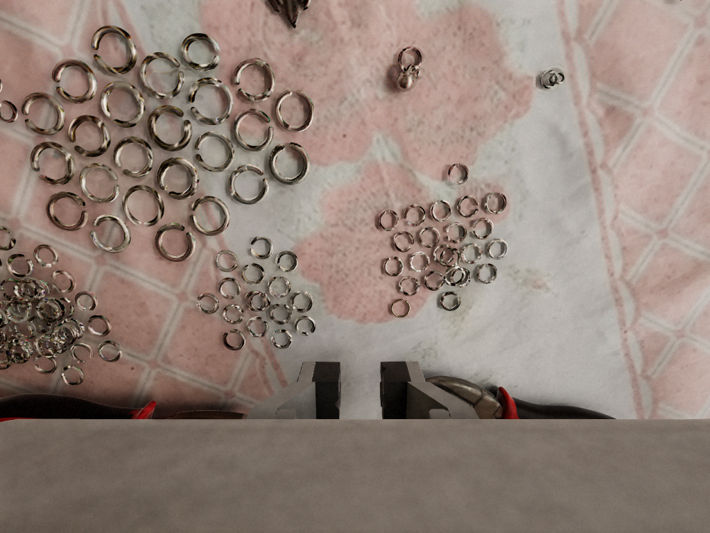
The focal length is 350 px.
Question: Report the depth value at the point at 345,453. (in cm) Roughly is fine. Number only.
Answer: 8

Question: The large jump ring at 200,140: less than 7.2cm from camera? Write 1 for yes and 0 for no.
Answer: 0

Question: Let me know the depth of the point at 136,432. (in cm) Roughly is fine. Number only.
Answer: 8

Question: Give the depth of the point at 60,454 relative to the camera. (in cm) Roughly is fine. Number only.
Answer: 8

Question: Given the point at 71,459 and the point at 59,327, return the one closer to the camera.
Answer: point at 71,459

